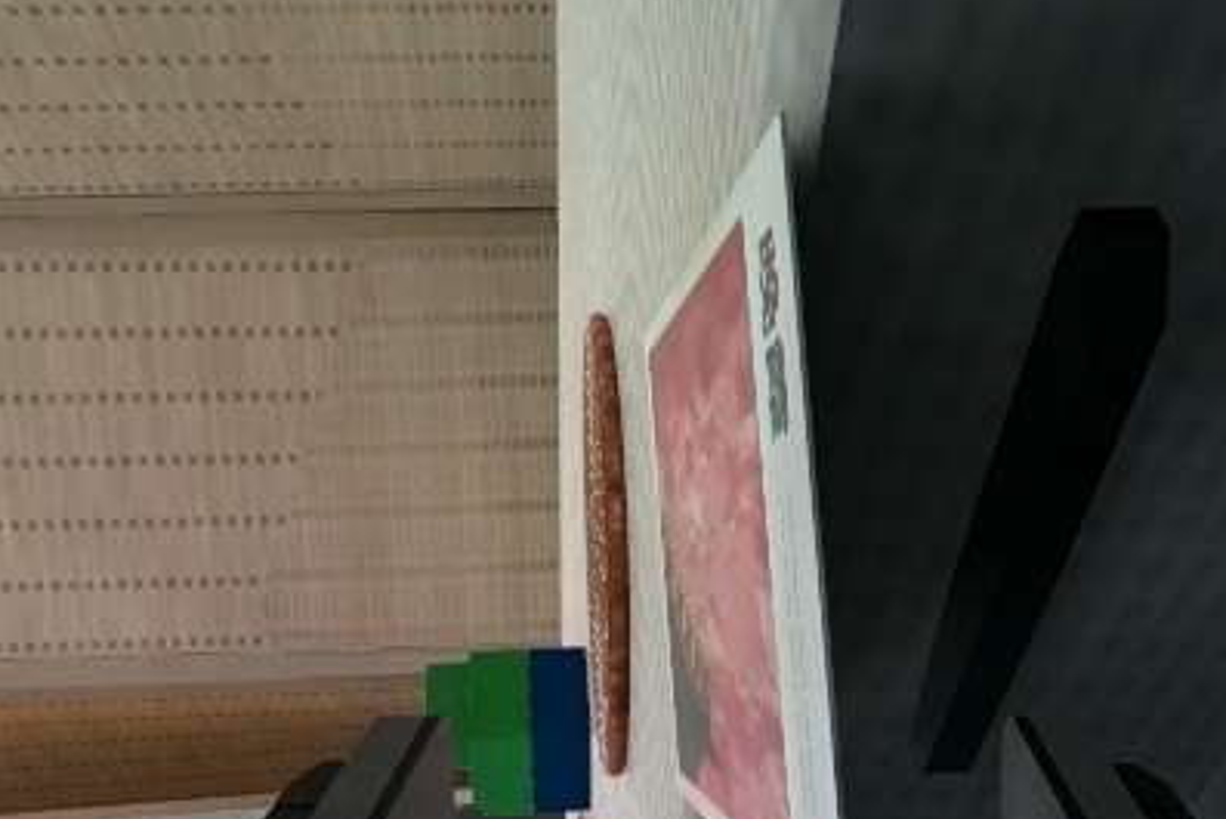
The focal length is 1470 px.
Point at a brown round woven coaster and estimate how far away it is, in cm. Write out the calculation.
Pixel: (606, 400)
Endpoints: (597, 312), (616, 775)
Size in the image = √((616 - 597)² + (775 - 312)²) = 463 px
True size ≈ 14.9 cm
Distance from the camera = focal length · true size / size in the image = 1470 · 14.9 / 463 = 47.3 cm
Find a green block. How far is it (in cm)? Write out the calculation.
Pixel: (498, 734)
Endpoints: (477, 652), (477, 806)
Size in the image = 806 - 652 = 154 px
True size ≈ 8.1 cm
Distance from the camera = focal length · true size / size in the image = 1470 · 8.1 / 154 = 77.3 cm
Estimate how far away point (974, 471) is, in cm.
21.8
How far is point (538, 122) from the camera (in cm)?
138.4
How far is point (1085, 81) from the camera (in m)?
0.17
